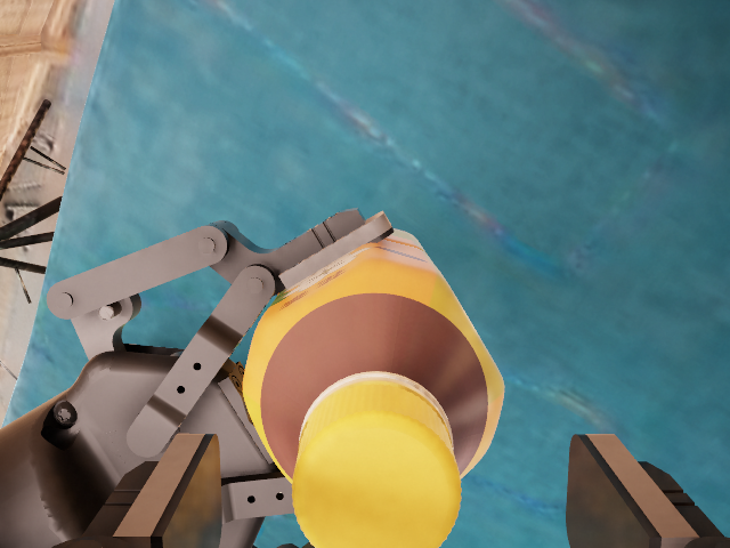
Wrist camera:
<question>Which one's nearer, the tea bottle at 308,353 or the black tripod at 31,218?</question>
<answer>the tea bottle</answer>
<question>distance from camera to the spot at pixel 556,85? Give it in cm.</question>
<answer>37.9 centimetres</answer>
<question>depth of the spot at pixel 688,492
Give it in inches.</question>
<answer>16.9 inches</answer>
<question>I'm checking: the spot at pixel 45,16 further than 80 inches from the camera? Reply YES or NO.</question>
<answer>NO</answer>
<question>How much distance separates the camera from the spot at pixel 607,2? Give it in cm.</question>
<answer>35.7 centimetres</answer>
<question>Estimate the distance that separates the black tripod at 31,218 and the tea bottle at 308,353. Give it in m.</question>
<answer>1.283 metres</answer>
